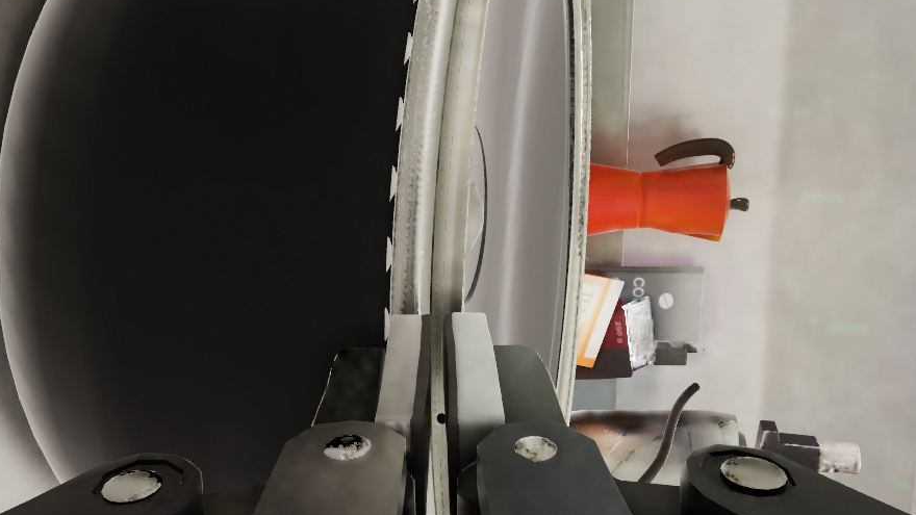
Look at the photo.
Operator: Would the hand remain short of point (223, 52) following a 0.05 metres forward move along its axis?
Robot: no
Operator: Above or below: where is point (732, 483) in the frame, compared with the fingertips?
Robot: below
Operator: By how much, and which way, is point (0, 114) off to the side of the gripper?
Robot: left: 0.100 metres
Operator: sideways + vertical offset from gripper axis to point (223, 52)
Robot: left: 0.039 metres, then up: 0.048 metres
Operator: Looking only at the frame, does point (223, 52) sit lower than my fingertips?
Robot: no
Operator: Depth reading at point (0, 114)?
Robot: roughly 0.178 metres
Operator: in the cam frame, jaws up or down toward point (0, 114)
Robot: up
